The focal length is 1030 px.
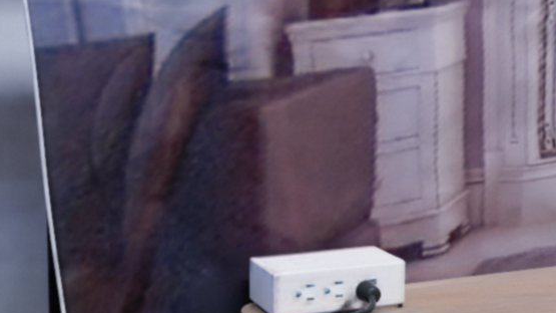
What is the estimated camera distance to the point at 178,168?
1.003m

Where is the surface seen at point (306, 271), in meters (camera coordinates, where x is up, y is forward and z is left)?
(-0.109, 0.989, -0.027)

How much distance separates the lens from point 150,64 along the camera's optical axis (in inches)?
37.92

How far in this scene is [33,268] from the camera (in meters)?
1.669

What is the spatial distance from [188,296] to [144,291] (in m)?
0.050

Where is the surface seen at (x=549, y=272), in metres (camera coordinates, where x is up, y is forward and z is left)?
(-0.130, 1.165, -0.304)

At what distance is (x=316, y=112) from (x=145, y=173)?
0.183 m

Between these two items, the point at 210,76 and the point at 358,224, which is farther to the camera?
the point at 358,224

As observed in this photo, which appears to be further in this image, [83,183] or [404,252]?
[404,252]

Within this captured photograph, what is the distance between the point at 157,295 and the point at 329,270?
0.169 meters

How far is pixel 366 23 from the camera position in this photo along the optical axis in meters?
1.043

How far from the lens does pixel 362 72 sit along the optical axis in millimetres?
1050

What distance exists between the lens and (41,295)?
168.0cm

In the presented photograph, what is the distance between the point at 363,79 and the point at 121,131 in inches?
10.09

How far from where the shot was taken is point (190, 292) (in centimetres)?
103.1

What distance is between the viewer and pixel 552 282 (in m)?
1.127
